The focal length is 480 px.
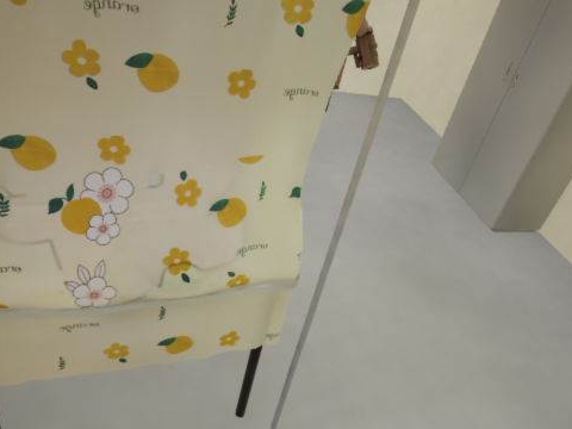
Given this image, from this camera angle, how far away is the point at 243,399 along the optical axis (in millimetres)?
1833

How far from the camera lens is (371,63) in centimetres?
168.8

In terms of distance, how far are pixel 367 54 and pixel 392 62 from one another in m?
0.665

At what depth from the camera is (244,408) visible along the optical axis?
6.134 feet

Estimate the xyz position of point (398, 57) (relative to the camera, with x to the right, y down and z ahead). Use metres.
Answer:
(0.247, -0.344, 1.057)

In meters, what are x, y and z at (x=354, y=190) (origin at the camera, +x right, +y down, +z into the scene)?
(0.178, -0.063, 1.254)

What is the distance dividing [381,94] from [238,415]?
1.379 metres

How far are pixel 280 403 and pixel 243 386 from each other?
15.0cm

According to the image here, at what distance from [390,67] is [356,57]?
70.6 cm

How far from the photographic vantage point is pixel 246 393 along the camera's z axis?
71.31 inches

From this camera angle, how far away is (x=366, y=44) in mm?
1686

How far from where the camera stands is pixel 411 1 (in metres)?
0.994

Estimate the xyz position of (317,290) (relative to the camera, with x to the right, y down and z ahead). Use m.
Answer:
(0.096, 0.229, 1.460)

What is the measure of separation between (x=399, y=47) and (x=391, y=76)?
66 mm

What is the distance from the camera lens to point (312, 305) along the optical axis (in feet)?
4.910

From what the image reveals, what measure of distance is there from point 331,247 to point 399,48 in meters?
0.567

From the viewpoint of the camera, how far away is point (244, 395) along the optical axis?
181.6cm

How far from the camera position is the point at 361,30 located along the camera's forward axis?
160.7 cm

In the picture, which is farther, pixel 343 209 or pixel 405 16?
pixel 343 209
